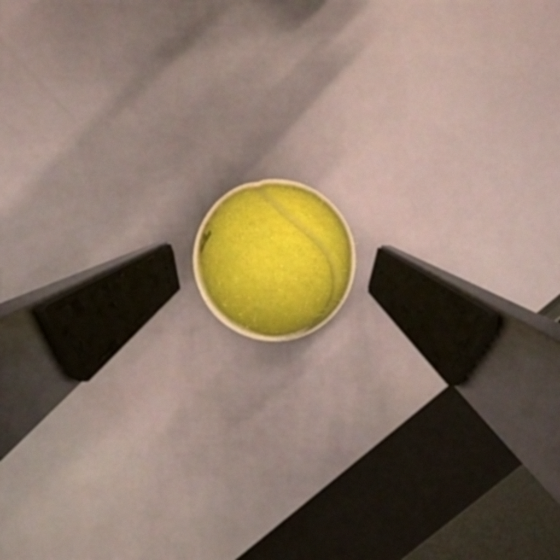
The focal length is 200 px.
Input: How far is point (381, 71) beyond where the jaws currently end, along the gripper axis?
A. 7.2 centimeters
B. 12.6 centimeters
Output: A.
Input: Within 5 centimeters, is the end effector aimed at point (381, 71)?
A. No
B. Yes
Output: A.
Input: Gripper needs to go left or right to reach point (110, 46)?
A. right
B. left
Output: B.
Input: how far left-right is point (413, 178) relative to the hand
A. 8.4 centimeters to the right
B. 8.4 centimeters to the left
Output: A.
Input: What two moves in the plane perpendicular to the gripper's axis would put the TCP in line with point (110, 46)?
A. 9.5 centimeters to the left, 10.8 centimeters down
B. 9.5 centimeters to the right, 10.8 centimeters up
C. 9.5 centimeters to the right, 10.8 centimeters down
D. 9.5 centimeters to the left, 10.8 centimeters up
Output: D.
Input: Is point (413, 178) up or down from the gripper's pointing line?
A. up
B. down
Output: A.
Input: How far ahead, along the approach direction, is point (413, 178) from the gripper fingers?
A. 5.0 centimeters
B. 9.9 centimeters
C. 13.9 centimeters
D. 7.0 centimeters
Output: A.
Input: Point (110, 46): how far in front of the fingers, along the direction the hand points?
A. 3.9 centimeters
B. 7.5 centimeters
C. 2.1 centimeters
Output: B.
